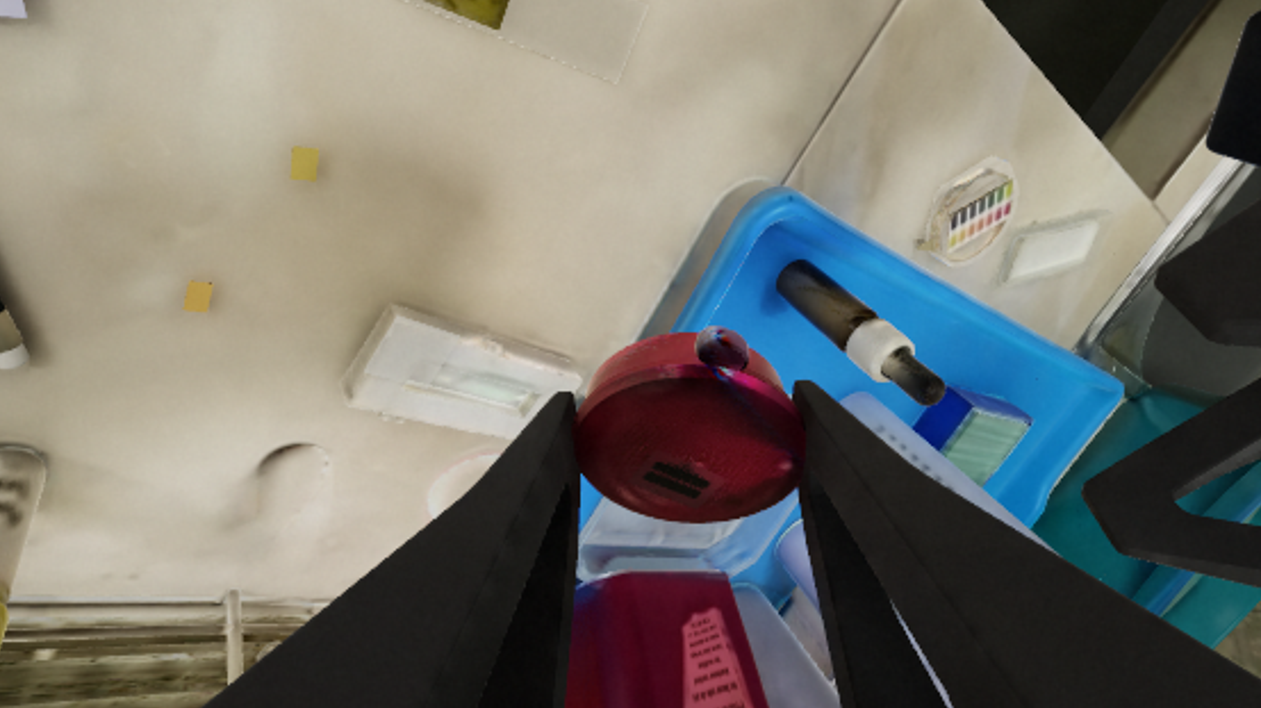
1. Measure the width of the dark red round container seen at (x=665, y=456) from the image. Use cm. Reply in plain English.
About 3.5 cm, judging by the image.
2. What is the true 3D distance from the dark brown dropper bottle seen at (x=820, y=306) to the dark red round container seen at (x=665, y=456) (cm)? Reply in plain English.
17.8 cm or so.
3. What's the depth of the white box seen at (x=538, y=372) in this frame (cm)? Reply in plain English.
Around 24.7 cm.
